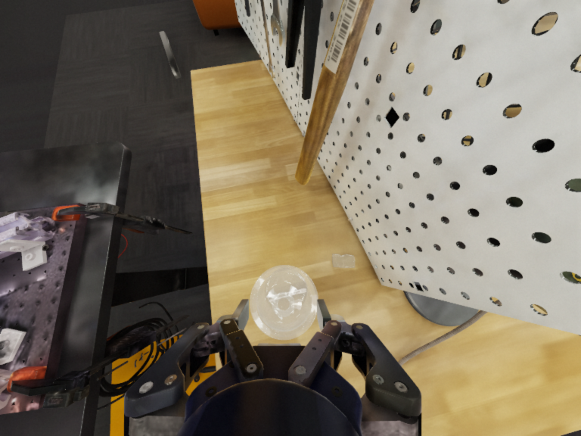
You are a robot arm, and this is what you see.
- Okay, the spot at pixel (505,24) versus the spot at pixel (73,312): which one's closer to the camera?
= spot at pixel (505,24)
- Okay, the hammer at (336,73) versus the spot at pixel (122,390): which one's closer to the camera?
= hammer at (336,73)
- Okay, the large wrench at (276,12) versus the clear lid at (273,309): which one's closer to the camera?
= clear lid
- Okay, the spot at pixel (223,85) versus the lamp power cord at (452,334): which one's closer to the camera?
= lamp power cord at (452,334)
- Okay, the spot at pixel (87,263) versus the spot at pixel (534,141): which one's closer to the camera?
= spot at pixel (534,141)
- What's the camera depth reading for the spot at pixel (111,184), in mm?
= 339
